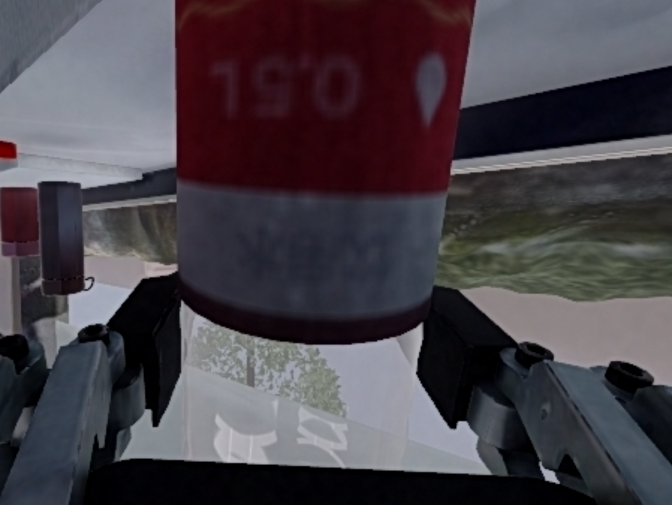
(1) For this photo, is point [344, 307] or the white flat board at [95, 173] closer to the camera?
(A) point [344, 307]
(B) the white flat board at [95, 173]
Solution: A
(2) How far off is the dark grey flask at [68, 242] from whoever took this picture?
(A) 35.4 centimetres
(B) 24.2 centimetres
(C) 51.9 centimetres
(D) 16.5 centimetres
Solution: C
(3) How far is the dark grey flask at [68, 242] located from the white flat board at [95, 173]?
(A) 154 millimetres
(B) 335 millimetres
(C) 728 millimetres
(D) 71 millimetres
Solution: A
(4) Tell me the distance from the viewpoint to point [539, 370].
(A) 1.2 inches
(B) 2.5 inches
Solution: B
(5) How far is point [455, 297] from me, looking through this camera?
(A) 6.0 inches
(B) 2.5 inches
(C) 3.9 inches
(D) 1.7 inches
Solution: C
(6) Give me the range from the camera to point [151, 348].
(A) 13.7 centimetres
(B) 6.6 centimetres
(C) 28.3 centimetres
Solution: B
